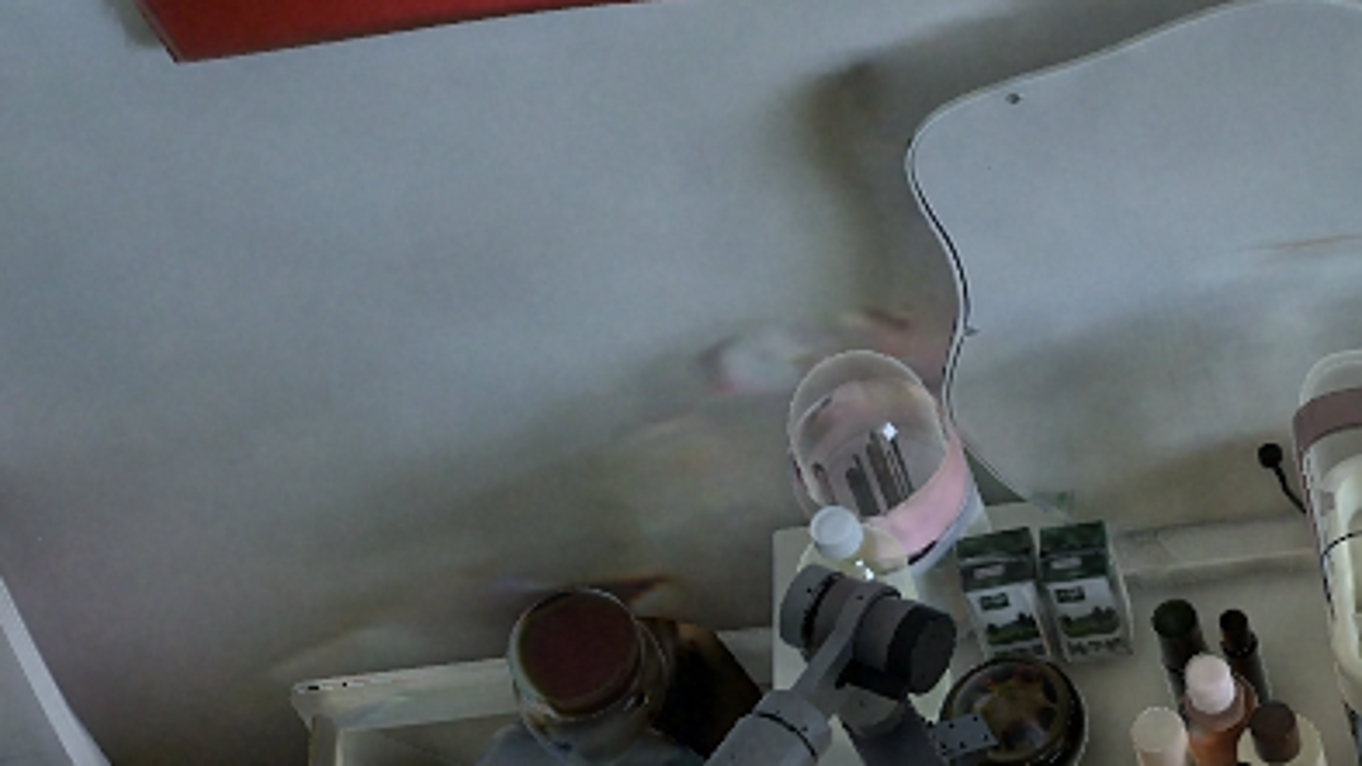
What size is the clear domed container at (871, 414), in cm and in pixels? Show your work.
True size ≈ 10.3 cm
Edges: (827, 360), (900, 505)
Apparent size = √((900 − 827)² + (505 − 360)²) = 162 px
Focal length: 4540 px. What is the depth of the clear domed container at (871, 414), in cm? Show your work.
Depth = focal length × true size / apparent size = 4540 × 10.3 / 162 = 288.7 cm
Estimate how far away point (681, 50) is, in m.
2.65
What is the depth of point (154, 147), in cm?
271.0
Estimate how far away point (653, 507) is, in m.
3.07
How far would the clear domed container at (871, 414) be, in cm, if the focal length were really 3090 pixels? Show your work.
Depth = focal length × true size / apparent size = 3090 × 10.3 / 162 = 196.5 cm
